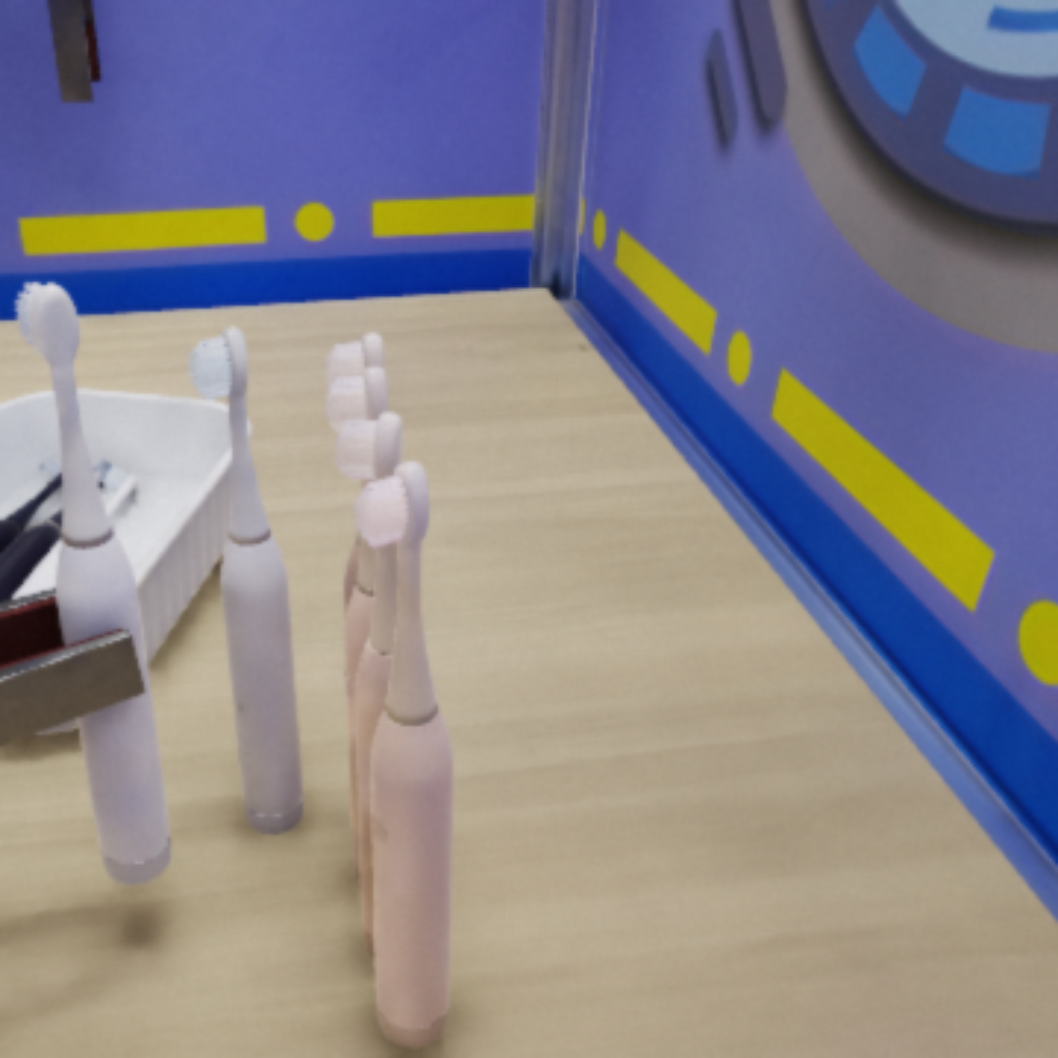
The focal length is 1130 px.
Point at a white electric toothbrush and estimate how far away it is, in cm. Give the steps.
Pixel: (119, 771)
Edges: (56, 587), (134, 576)
Size in the image = √((134 - 56)² + (587 - 576)²) = 79 px
Real size ≈ 2.3 cm
Distance from the camera = focal length × real size / size in the image = 1130 × 2.3 / 79 = 32.9 cm
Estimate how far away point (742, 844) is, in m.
0.44
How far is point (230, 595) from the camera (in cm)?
39.5
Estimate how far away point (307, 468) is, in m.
0.73
